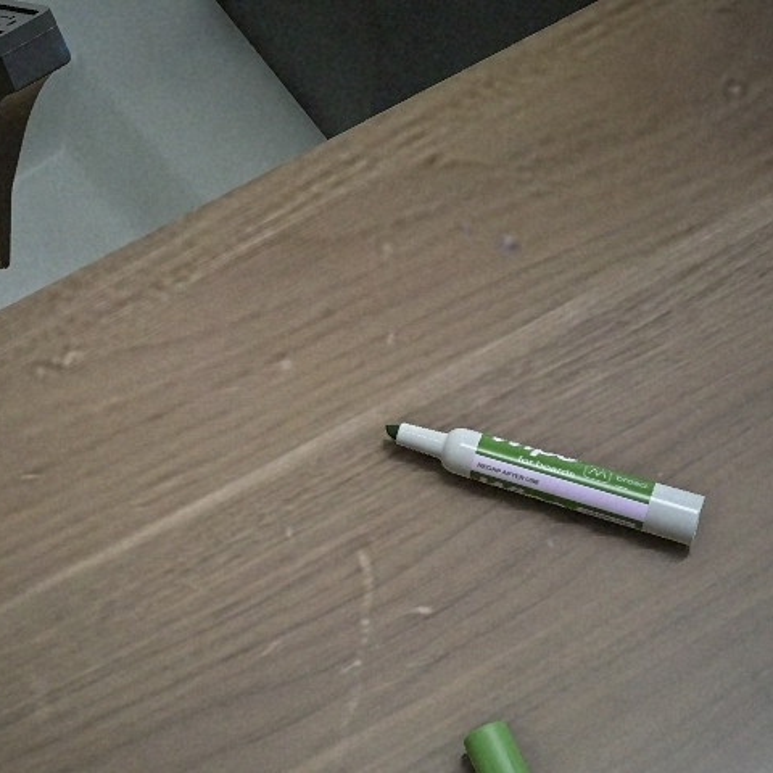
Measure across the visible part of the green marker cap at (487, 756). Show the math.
Physical size ≈ 1.6 cm
Edges: (471, 764), (515, 744)
Size in pixels = sqrt((515 - 471)^2 + (764 - 744)^2) = 48 px
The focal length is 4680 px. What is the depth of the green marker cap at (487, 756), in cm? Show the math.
Distance from the camera = focal length * physical size / size in pixels = 4680 * 1.6 / 48 = 156.0 cm
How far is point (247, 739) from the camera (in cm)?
162.3
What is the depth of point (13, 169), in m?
1.414
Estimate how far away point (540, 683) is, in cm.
163.8
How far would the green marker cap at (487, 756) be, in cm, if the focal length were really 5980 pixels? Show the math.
Distance from the camera = focal length * physical size / size in pixels = 5980 * 1.6 / 48 = 199.3 cm
